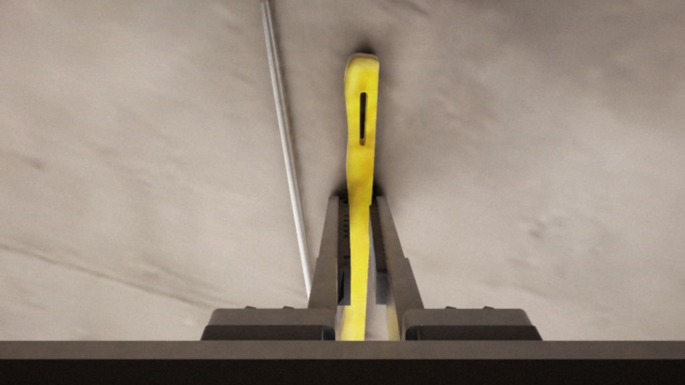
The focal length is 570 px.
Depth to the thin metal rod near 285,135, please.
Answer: 200 mm
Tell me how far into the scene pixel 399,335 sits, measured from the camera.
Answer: 126 mm
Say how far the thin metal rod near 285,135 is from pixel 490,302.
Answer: 106 mm
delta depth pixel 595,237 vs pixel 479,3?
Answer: 31 mm
